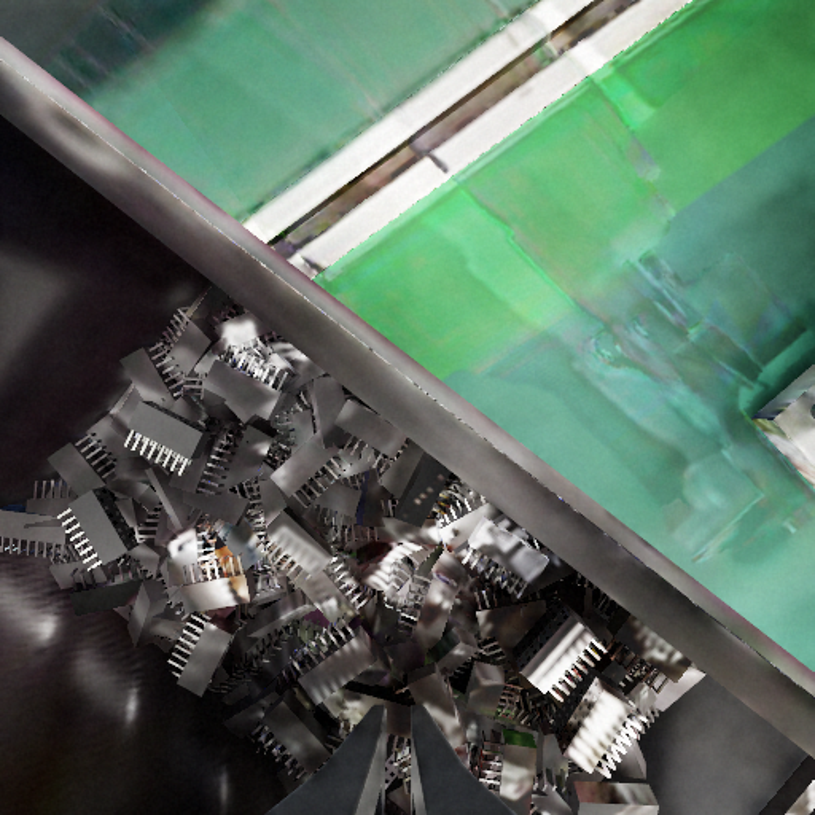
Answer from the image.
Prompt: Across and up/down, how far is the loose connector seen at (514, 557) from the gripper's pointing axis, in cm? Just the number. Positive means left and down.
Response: (-3.2, -3.2)

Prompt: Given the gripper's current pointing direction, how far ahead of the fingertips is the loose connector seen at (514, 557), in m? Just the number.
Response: 0.020

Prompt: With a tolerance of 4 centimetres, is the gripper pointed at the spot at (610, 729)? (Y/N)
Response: N

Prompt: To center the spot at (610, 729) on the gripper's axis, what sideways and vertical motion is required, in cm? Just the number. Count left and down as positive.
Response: (-5.5, 1.0)

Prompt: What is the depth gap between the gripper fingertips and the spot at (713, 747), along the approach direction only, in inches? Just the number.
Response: 0.7

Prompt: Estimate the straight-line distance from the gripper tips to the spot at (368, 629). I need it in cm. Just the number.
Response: 3.7

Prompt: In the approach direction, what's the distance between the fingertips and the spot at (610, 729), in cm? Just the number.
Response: 1.4

